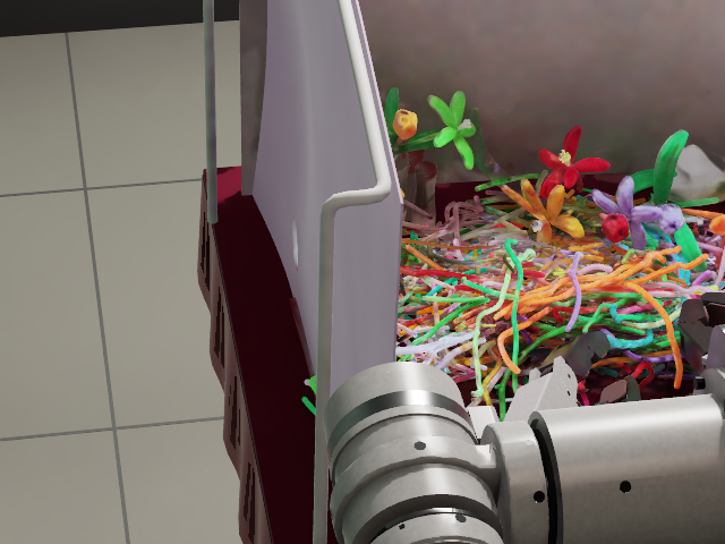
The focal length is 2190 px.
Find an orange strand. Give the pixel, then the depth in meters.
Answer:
(679, 376), 2.311 meters

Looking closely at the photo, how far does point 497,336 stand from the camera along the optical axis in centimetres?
238.5

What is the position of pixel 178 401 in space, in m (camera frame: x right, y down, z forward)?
(-0.287, 0.202, 3.420)

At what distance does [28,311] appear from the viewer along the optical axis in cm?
357.2

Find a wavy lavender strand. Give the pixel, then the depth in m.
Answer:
(578, 255), 2.393 m

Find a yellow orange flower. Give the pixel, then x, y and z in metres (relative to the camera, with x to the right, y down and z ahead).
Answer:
(562, 222), at (0.224, -0.055, 2.454)

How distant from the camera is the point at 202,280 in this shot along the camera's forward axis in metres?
2.738

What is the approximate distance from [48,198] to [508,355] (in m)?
1.611

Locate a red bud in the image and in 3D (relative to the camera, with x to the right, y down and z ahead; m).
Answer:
(616,227), at (0.279, -0.049, 2.407)

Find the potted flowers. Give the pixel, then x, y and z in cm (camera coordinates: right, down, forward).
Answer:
(454,133), at (10.3, -15.5, 245.2)

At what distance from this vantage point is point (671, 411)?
5.013ft

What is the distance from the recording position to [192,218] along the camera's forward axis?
12.358 ft

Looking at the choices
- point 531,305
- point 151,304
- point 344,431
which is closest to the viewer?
point 344,431

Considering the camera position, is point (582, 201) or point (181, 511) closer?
point (582, 201)

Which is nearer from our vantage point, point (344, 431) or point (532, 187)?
point (344, 431)

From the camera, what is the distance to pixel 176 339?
353.0 centimetres

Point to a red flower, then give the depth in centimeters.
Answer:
(572, 175), 244.8 centimeters

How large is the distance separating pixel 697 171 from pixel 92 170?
1.517m

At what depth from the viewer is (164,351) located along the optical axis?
3506mm

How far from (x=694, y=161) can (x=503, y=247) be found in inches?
11.86

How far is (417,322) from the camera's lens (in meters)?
2.395

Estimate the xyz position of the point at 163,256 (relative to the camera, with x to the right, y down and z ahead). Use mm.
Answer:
(-334, -26, 3686)

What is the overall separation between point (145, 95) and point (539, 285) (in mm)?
1767
